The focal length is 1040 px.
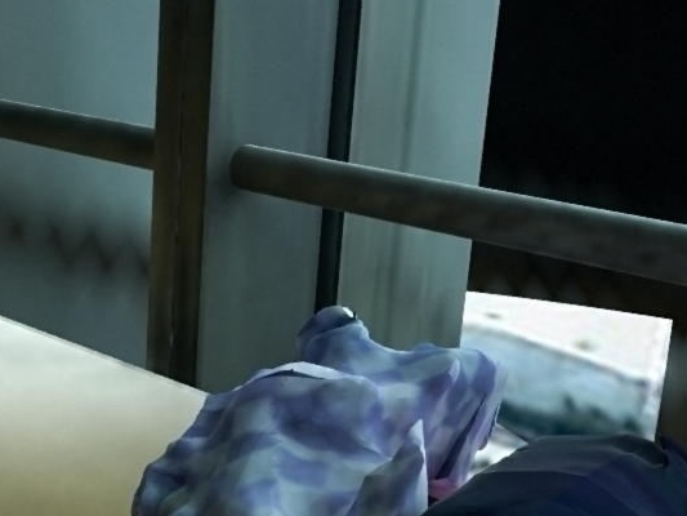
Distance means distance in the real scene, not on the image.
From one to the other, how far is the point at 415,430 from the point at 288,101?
1.718 feet

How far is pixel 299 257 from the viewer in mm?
962

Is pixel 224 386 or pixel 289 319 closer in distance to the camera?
pixel 224 386

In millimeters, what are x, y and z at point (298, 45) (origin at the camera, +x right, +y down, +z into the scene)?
(-39, -182, 898)

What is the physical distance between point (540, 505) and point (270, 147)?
1.872 feet

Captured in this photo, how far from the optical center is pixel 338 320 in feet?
1.837

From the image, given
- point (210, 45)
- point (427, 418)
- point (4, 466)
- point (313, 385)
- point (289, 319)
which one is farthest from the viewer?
point (289, 319)

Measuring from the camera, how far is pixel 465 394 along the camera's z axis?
0.523 m

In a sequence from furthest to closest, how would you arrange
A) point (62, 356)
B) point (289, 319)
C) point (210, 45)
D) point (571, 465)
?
point (289, 319) > point (62, 356) > point (210, 45) > point (571, 465)

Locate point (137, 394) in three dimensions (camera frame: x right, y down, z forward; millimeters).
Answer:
(-160, 105, 803)

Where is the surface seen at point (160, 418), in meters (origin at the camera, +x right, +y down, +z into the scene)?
(-0.134, 0.118, 0.760)

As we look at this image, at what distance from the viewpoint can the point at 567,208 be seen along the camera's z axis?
701mm

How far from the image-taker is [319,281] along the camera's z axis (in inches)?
39.25

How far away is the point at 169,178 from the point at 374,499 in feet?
1.660

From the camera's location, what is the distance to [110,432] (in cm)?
72.7

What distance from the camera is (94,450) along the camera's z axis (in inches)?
27.42

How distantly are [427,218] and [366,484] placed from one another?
365 mm

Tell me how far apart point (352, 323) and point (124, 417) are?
28.4 cm

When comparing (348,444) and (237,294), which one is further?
(237,294)

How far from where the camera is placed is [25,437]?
70.7 cm

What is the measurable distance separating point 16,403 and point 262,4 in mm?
369

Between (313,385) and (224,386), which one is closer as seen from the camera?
(313,385)

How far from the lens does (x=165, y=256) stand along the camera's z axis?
0.876m
